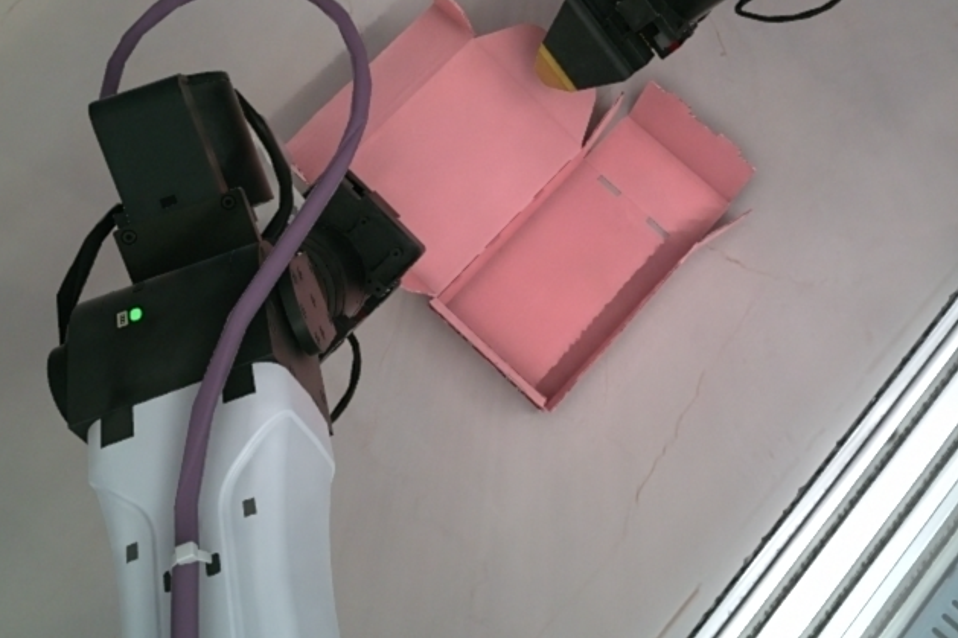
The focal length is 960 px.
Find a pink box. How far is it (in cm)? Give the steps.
Position in the image: (475, 108)
Edges: (382, 50), (654, 293)
Size in the image = √((654 - 382)² + (293 - 50)²) = 365 px
Physical size ≈ 24.6 cm
Depth = focal length × physical size / size in the image = 960 × 24.6 / 365 = 64.7 cm
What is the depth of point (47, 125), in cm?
68.6
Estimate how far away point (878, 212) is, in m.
0.68
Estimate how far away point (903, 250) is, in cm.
67.3
